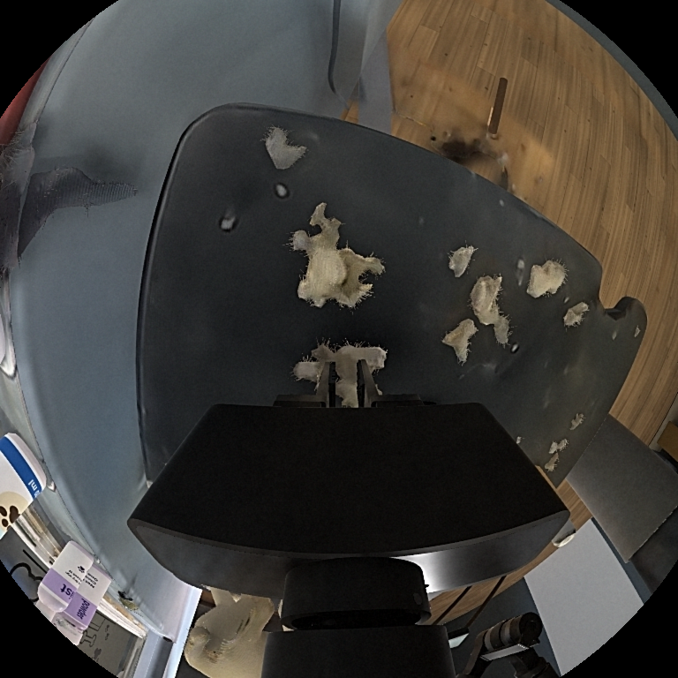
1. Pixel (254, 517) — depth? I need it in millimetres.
Around 64 mm.
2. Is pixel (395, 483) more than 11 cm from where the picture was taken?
No.
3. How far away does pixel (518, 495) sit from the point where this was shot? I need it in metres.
Around 0.065 m.
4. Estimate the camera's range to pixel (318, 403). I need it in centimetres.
Around 13.1 cm.
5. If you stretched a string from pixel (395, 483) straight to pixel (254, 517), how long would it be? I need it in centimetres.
Around 4.4 cm.
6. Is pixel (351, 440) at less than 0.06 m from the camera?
No.
